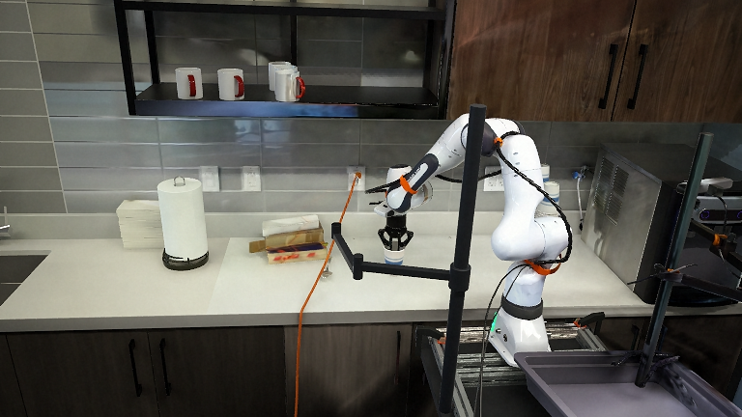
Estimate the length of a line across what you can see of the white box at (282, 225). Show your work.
Physical size ≈ 22.9 cm
Endpoints: (262, 229), (317, 220)
Size in pixels = sqrt((317 - 262)^2 + (229 - 220)^2) = 56 px
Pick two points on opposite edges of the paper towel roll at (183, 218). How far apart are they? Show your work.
Physical size ≈ 15.5 cm
Endpoints: (161, 221), (204, 216)
Size in pixels = sqrt((204 - 161)^2 + (221 - 216)^2) = 43 px
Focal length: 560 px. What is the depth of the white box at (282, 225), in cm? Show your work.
Distance = focal length * physical size / size in pixels = 560 * 22.9 / 56 = 229.0 cm
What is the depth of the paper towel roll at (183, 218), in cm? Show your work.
Distance = focal length * physical size / size in pixels = 560 * 15.5 / 43 = 201.9 cm
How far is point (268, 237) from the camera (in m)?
2.236
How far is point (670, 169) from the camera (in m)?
2.032
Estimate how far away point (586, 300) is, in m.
2.027
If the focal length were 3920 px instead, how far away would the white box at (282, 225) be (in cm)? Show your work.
Distance = focal length * physical size / size in pixels = 3920 * 22.9 / 56 = 1603.0 cm
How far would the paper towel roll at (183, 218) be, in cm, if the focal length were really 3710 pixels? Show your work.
Distance = focal length * physical size / size in pixels = 3710 * 15.5 / 43 = 1337.3 cm
